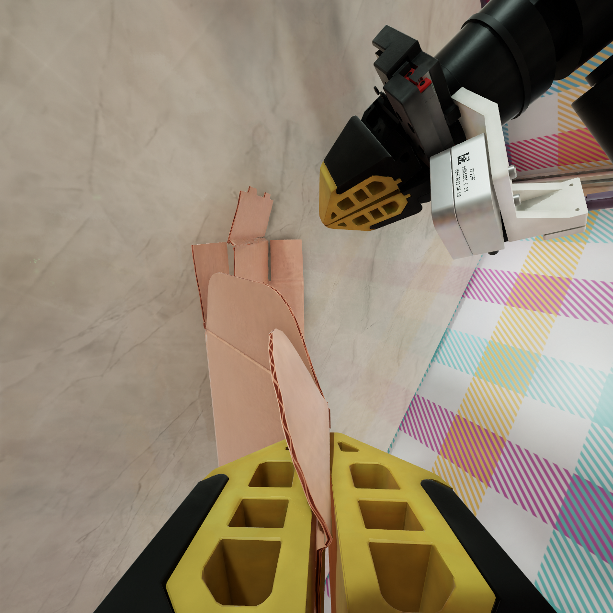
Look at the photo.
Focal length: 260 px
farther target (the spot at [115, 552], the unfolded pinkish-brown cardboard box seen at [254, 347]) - the spot at [115, 552]
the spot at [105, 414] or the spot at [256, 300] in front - the spot at [256, 300]
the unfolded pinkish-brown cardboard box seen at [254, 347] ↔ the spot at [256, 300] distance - 2.3 centimeters
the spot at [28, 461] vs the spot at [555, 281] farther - the spot at [555, 281]
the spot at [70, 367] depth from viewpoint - 20.0 centimeters
